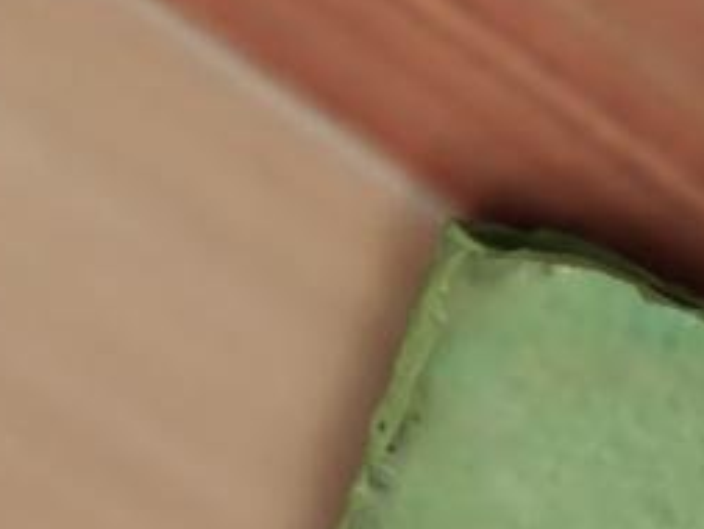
Looking through the camera, pixel (176, 516) is about 165 mm away.
Seen from the camera, pixel (363, 112) lies at a depth of 154 mm.
The camera's distance to pixel (51, 282) comes out to 160 mm.
The 3D distance between pixel (363, 112) and pixel (293, 240) comes to 11 mm.
The straight-line distance between pixel (424, 112) and pixel (301, 87) is 9 mm.
